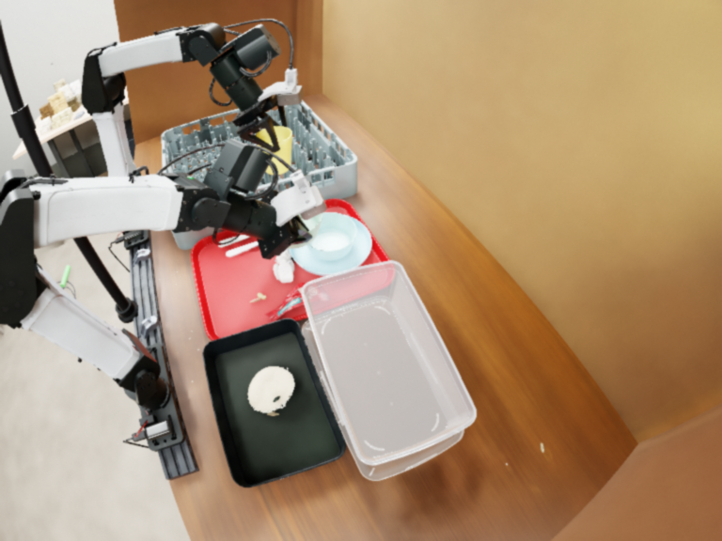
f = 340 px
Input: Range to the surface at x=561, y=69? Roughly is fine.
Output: 43 centimetres.
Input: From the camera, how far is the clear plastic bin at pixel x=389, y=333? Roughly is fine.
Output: 63 centimetres.
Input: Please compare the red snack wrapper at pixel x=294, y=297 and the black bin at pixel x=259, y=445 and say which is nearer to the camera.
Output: The black bin.
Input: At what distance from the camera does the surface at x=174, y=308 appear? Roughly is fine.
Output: 65 centimetres.
